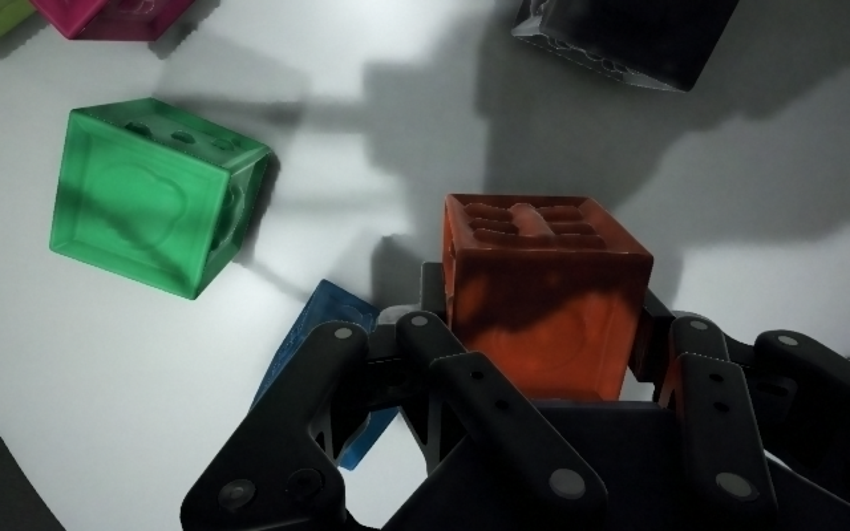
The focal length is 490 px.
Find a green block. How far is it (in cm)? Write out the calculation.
Pixel: (114, 197)
Opposite edges: (62, 160), (246, 225)
Size in pixels = √((246 - 62)² + (225 - 160)²) = 195 px
Actual size ≈ 7.4 cm
Depth = focal length · actual size / size in pixels = 490 · 7.4 / 195 = 18.6 cm
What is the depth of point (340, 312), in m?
0.229
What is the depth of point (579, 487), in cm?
7.1
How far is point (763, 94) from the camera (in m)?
0.210
